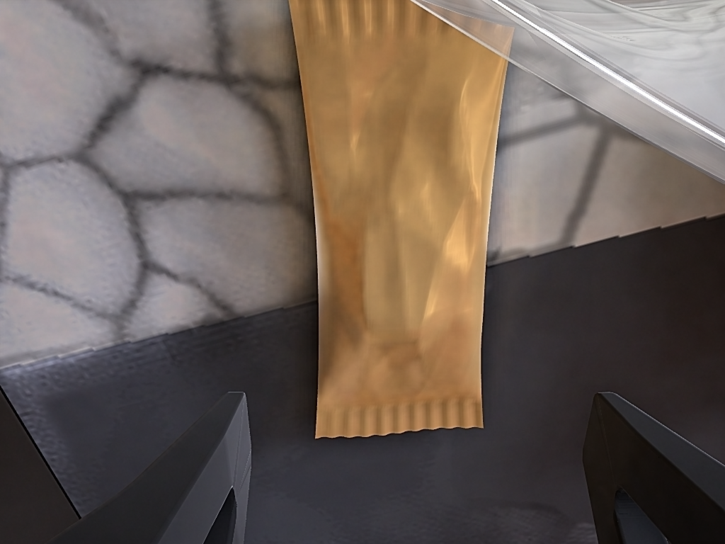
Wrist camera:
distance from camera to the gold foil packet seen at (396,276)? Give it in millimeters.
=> 121mm.
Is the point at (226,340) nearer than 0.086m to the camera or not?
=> No.
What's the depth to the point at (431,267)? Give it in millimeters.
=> 121mm.
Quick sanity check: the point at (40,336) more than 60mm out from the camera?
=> Yes.
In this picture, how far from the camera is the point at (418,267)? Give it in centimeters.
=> 12.1cm.
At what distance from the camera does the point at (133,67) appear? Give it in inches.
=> 4.6in.
